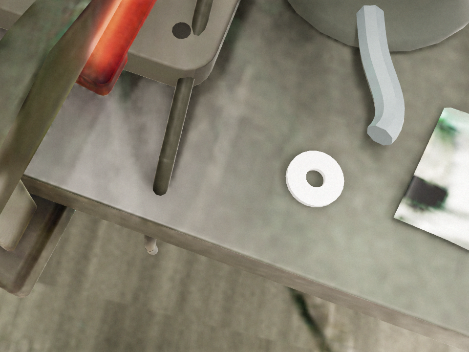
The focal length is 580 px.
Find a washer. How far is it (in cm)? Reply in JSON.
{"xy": [334, 173], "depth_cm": 19.3}
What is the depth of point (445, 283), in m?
0.19
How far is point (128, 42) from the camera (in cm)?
17.4
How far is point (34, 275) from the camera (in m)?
0.21
